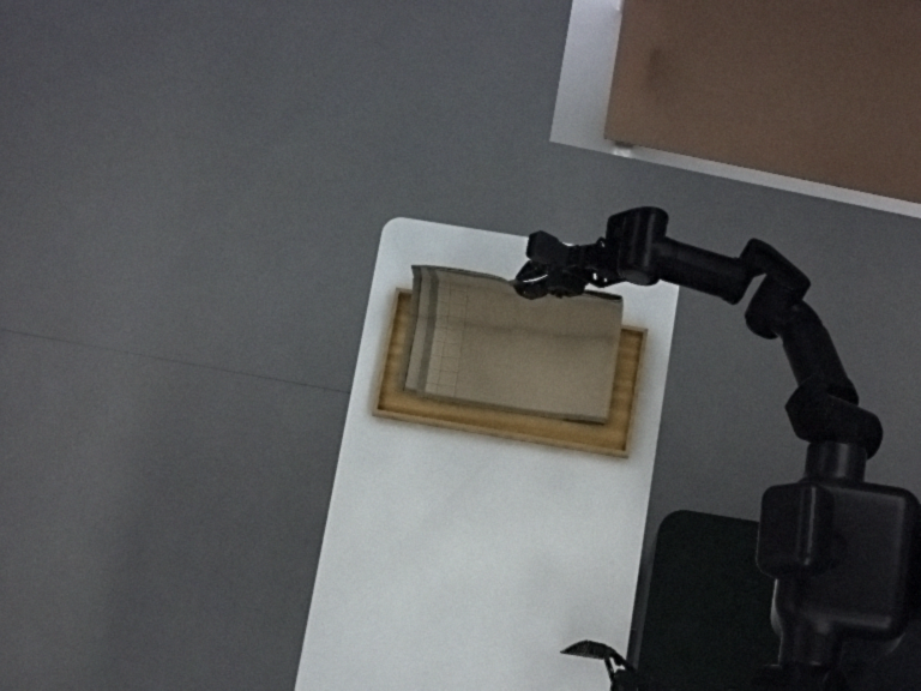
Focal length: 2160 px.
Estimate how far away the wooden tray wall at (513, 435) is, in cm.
416.0
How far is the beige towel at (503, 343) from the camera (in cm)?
419.8
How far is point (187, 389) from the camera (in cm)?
502.5
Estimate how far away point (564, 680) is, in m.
4.017
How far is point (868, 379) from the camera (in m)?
5.022
